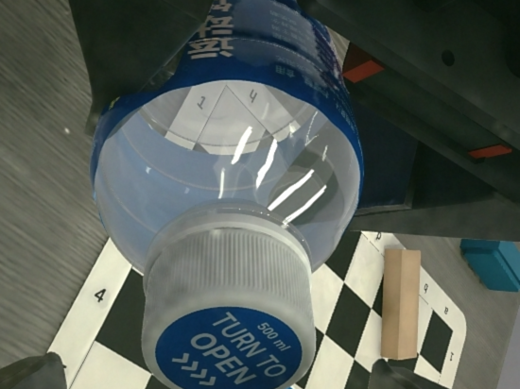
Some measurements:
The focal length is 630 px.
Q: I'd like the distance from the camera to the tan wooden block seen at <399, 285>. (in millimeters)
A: In this image, the depth of the tan wooden block seen at <399, 285> is roughly 422 millimeters.
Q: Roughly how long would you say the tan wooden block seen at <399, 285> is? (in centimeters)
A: The longest visible dimension of the tan wooden block seen at <399, 285> is 7.4 centimeters.
